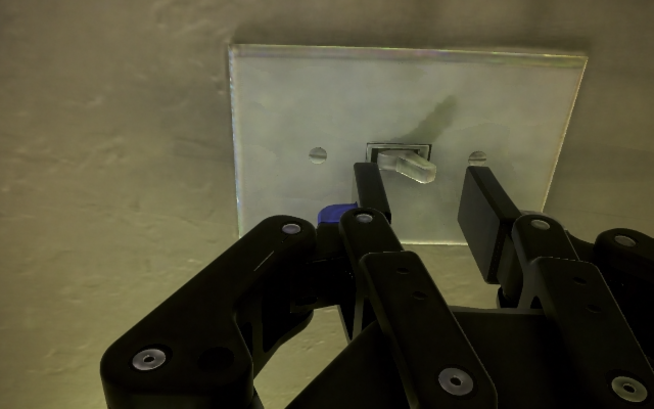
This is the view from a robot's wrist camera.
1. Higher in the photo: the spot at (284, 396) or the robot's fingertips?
the robot's fingertips
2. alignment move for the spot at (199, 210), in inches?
3.2 in left and 0.9 in down
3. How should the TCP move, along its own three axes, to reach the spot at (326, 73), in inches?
1.2 in left, 1.4 in up and 0.8 in forward
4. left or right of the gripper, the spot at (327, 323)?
left
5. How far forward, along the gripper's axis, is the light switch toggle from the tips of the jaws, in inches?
0.7 in
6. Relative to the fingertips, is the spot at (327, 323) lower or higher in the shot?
lower
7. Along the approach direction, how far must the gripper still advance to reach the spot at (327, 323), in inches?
1.3 in
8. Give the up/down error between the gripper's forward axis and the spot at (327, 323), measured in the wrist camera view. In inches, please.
3.3 in down
